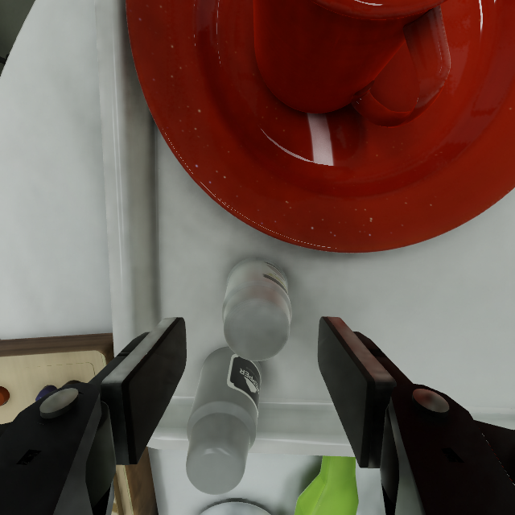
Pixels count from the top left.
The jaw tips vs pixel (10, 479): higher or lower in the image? Higher.
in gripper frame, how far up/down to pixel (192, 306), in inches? Down by 0.7 in.
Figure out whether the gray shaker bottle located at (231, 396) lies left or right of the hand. Left.
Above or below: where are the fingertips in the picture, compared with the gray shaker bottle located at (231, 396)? Above.
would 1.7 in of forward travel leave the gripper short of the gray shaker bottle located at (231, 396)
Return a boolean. False
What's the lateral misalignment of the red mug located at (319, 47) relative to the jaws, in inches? Right by 1.1 in.
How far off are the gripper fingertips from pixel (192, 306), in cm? 9.0 cm.
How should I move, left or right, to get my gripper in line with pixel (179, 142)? Left.
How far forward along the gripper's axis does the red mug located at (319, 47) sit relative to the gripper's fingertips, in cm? 1.9 cm.
